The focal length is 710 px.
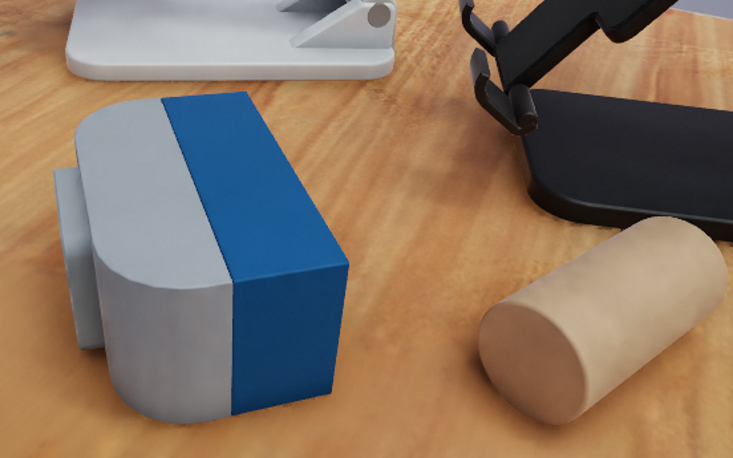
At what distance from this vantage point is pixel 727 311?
16.9 cm

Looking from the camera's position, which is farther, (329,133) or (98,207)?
(329,133)

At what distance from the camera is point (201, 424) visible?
0.407 ft

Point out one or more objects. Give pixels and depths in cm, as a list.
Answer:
- white phone stand [150, 24]: 25.0 cm
- small wooden cylinder [657, 278]: 13.7 cm

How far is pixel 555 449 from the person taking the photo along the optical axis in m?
0.130

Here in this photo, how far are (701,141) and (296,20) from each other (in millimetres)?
145

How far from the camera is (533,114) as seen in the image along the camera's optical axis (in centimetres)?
17.5

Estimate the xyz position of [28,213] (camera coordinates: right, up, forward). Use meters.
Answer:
(-0.081, 0.004, 0.166)

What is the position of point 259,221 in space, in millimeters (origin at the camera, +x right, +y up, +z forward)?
(-18, 1, 121)

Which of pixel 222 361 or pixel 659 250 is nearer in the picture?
pixel 222 361

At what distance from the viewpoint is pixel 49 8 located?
271 mm

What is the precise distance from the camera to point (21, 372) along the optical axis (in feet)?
0.419

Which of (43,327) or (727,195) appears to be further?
(727,195)

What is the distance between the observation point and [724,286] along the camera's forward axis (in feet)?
0.490

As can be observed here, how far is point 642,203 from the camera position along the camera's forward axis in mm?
189

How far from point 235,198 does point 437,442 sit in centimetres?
5.6

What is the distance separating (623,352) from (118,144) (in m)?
0.100

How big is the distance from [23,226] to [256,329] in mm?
79
